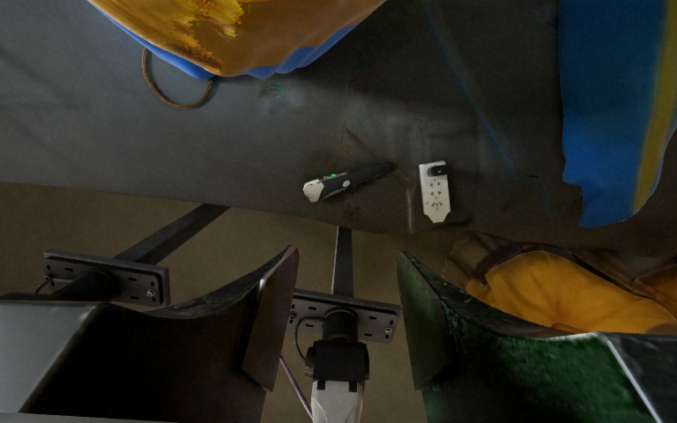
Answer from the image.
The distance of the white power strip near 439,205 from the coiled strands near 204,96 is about 0.489 m.
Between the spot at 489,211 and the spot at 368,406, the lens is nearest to the spot at 489,211.
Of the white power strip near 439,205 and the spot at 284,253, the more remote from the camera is the white power strip near 439,205.
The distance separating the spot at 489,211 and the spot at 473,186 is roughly 0.071 m.
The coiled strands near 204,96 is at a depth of 0.469 m.
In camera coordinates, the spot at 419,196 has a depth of 0.526 m.
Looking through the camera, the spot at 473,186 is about 0.510 m away.
